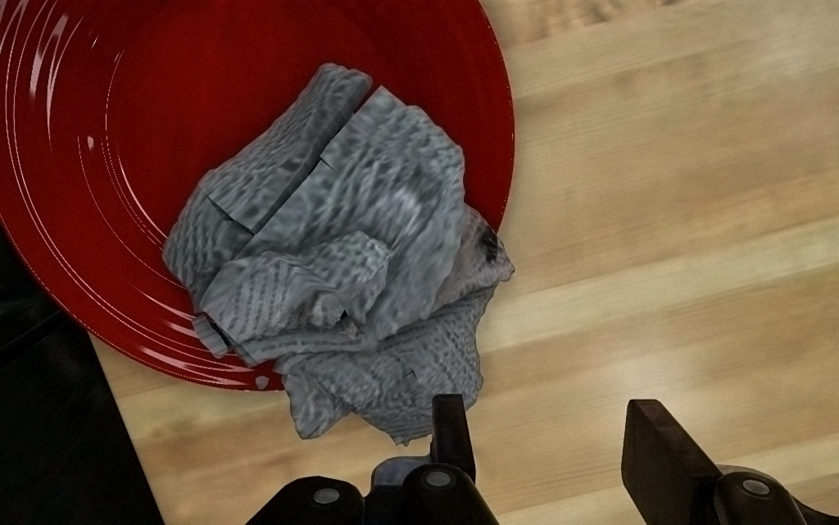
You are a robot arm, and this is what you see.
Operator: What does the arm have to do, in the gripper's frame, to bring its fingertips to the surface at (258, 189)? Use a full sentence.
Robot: My fingers reach the surface at (258, 189) once I move 0.100 meters to the left, 0.040 meters up and 0.149 meters forward.
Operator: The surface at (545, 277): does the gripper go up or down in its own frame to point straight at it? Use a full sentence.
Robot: In the gripper frame, pointing straight at the surface at (545, 277) requires the gripper to move down.
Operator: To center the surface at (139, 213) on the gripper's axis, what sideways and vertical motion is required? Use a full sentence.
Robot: Aligning the claw with the surface at (139, 213) in the tool frame takes 0.178 meters to the left and 0.021 meters up.
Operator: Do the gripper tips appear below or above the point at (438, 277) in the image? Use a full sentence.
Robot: The gripper tips appear below the point at (438, 277) in the image.
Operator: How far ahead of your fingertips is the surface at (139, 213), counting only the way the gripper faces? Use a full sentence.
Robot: Counting only the direction the gripper points, the surface at (139, 213) is ahead of the jaw tips by 0.210 meters.
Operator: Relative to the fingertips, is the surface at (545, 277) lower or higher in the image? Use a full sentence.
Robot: The surface at (545, 277) is higher in the image.
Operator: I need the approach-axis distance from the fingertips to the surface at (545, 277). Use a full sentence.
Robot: In the pointing direction, the distance still to close between the jaws and the surface at (545, 277) is 0.217 meters.
